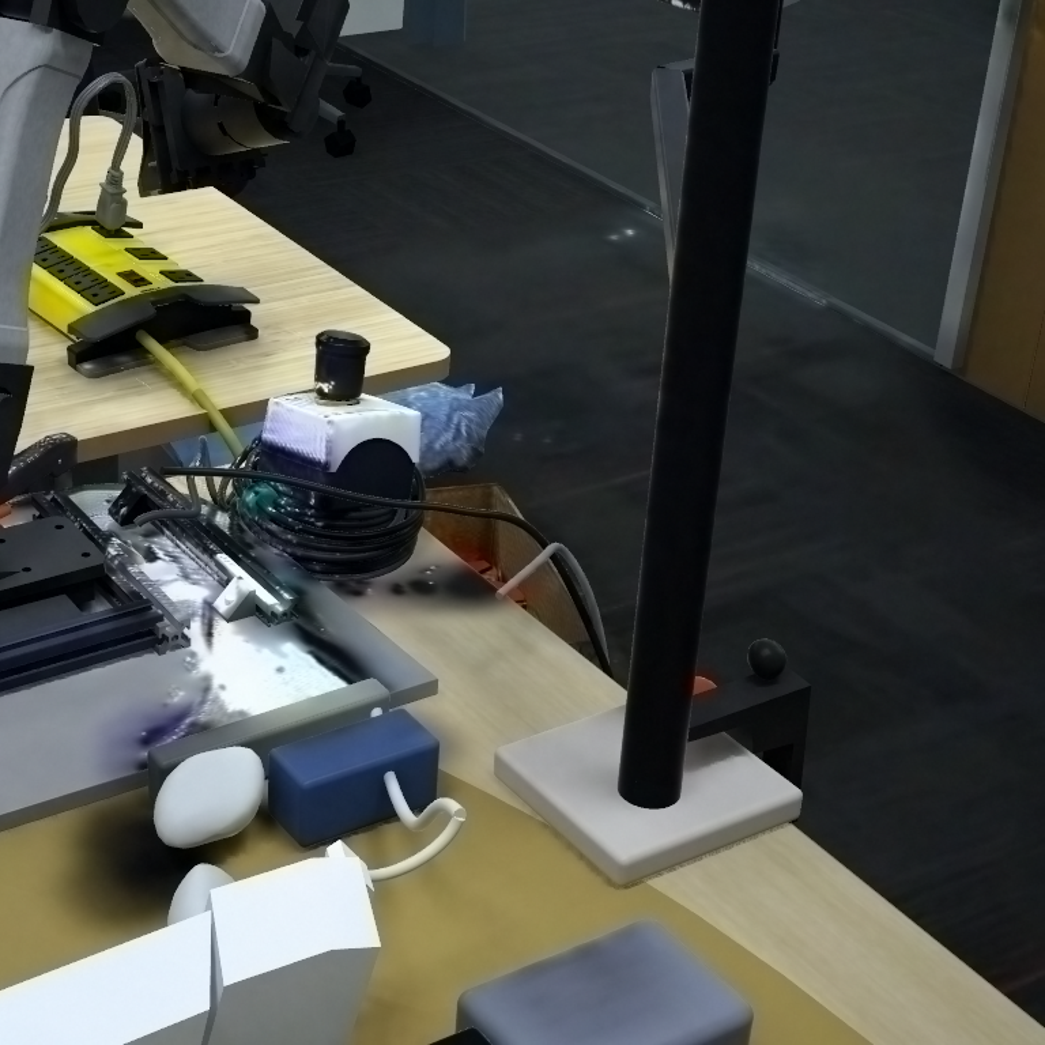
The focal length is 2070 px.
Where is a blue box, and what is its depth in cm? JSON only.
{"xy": [340, 784], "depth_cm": 111.3}
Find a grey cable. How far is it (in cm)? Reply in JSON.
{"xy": [74, 146], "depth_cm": 168.5}
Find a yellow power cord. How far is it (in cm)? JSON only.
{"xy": [210, 406], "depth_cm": 156.8}
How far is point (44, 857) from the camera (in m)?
1.109
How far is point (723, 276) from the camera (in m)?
0.983
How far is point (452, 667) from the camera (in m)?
1.286
